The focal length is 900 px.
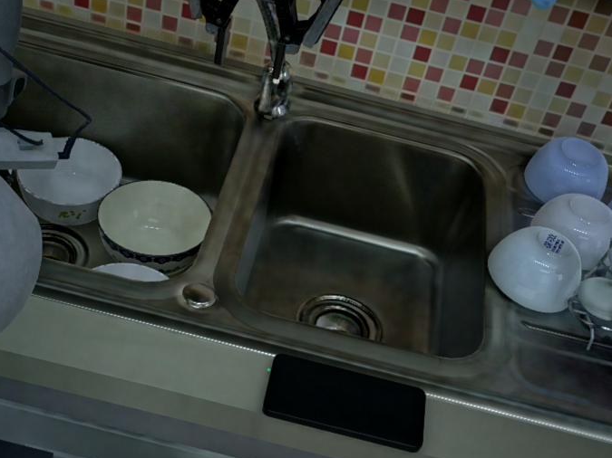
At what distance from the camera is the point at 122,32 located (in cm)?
129.1

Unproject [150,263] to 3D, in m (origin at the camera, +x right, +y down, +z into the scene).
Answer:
(-0.199, 0.045, 1.146)

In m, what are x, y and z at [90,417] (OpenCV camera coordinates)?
(-0.223, 0.195, 0.920)

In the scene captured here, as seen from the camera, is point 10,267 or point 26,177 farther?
point 26,177

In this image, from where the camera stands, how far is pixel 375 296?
4.134 feet

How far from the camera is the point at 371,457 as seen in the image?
857 mm

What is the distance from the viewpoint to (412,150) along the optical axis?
1239 millimetres

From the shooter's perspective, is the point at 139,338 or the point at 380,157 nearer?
the point at 139,338

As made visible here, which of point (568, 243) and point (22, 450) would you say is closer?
point (22, 450)

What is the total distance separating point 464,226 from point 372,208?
14.0 centimetres

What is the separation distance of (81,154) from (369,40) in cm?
44.3

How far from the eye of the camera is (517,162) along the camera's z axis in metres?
1.253

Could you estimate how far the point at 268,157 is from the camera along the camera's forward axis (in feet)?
3.744

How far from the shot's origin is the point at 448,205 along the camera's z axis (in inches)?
50.26

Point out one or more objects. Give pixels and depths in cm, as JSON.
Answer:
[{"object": "white bowl", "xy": [539, 275], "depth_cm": 101.4}, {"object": "black phone", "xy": [350, 391], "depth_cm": 86.7}]

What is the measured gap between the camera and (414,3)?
120.3 cm

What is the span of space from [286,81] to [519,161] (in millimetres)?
343

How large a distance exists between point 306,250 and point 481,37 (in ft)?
1.236
